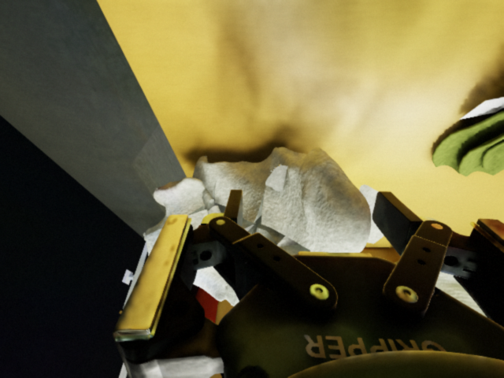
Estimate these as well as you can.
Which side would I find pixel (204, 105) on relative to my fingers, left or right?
Left!
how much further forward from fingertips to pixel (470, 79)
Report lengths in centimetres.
Something like 4.0 centimetres.
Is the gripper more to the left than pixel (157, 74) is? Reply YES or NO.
NO
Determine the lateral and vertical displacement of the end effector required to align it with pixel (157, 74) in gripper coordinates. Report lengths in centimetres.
Move 11.3 centimetres to the left and 7.2 centimetres up.
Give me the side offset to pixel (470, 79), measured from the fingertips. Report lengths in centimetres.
My estimate is 11.4 centimetres to the right.
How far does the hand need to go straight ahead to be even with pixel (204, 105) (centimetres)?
Close to 6.3 centimetres.
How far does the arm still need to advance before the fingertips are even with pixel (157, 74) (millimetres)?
Around 50 millimetres to go.
